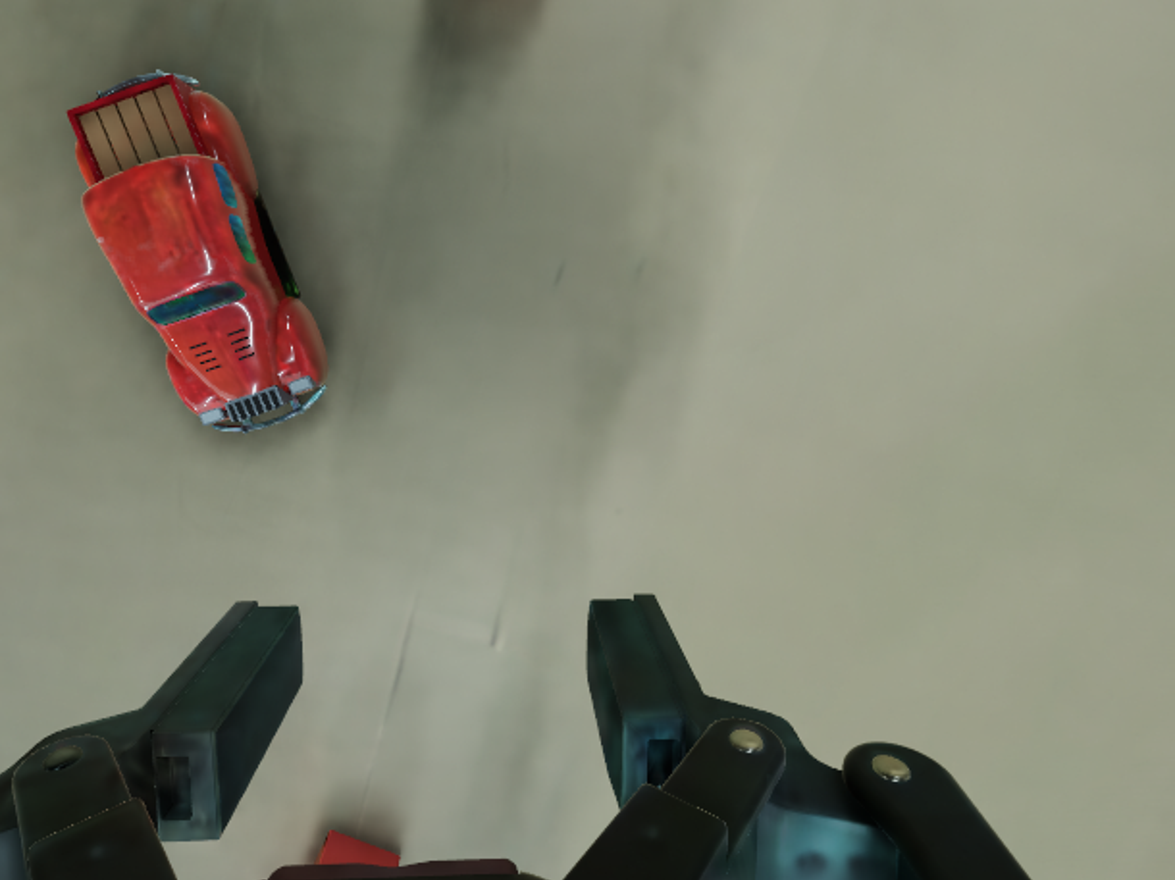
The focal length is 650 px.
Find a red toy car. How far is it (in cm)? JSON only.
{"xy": [162, 239], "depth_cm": 19.0}
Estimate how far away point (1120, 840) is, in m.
0.278
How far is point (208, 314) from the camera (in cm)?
20.5
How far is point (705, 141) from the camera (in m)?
0.234
